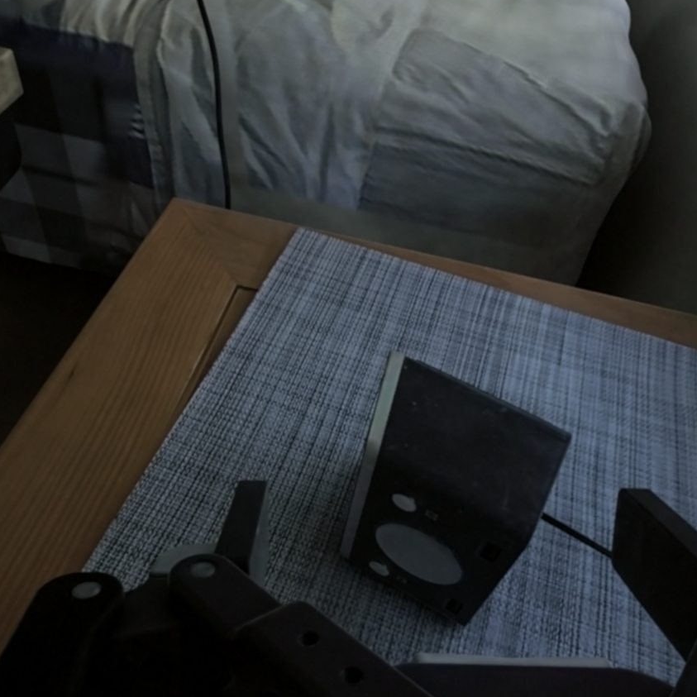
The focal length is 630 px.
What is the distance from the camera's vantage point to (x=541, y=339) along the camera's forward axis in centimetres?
43.5

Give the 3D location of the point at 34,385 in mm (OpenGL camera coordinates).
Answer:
(-551, -65, -1090)

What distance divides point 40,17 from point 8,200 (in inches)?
12.34

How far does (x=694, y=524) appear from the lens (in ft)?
1.162

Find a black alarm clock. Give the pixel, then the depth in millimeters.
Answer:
(424,476), 241 millimeters

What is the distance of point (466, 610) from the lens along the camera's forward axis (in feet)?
0.932

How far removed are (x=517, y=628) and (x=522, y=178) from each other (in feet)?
1.954

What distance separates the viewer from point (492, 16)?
879 millimetres

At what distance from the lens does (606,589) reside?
1.061ft

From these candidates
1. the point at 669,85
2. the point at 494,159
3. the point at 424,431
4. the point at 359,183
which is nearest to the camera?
the point at 424,431

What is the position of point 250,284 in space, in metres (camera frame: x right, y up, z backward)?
(-0.068, 0.045, -0.440)

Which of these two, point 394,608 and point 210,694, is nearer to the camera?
point 210,694

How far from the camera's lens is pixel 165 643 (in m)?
0.104

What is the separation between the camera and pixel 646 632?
1.020 ft

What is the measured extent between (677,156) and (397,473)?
2.594 feet

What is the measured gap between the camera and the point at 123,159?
859 mm

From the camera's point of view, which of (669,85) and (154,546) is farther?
(669,85)

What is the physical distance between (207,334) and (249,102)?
48.5 centimetres
